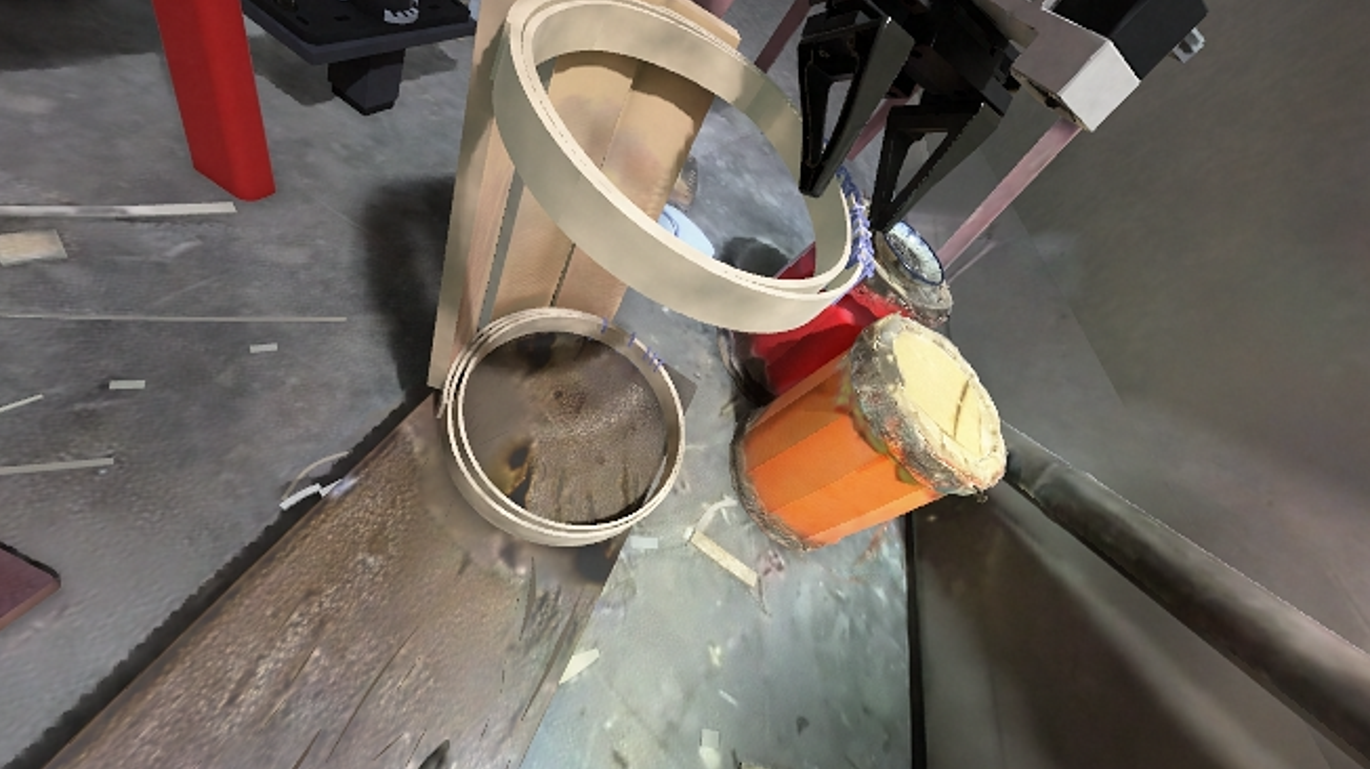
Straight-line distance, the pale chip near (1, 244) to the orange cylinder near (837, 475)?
Roughly 0.629 meters
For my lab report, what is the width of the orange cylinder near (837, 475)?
Roughly 0.165 meters
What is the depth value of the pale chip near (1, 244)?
Roughly 0.327 meters
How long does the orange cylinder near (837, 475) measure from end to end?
Roughly 0.286 meters
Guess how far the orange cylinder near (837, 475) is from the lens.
Roughly 0.470 meters
